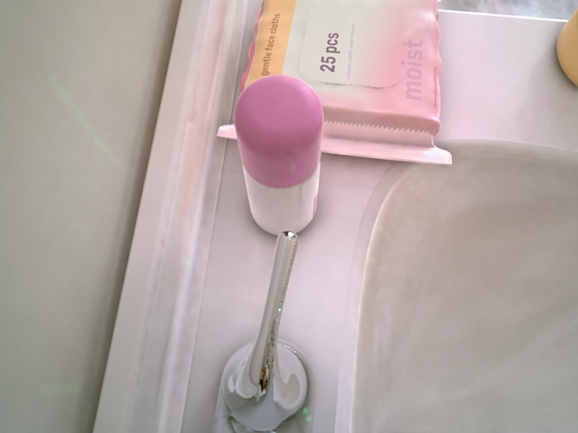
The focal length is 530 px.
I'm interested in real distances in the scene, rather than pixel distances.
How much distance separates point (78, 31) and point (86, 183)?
2.18 inches

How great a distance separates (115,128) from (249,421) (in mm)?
144

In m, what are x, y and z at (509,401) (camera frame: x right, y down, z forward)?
(0.165, 0.138, 0.398)

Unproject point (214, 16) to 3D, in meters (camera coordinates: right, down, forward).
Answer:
(-0.042, -0.114, 0.303)

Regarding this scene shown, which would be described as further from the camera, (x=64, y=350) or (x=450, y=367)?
(x=450, y=367)

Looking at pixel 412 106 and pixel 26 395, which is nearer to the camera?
pixel 26 395

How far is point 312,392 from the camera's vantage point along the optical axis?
0.889 ft

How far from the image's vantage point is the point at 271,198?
25.4 centimetres

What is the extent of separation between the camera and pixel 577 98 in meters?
0.34

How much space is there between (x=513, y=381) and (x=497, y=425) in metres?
0.04

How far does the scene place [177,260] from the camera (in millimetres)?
270

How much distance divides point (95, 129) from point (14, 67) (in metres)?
0.06

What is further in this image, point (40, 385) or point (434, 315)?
point (434, 315)

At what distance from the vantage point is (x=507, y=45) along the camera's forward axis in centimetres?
35.2

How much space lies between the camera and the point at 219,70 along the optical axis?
324 mm

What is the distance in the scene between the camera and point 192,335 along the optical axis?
294 millimetres

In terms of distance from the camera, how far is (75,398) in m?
0.21
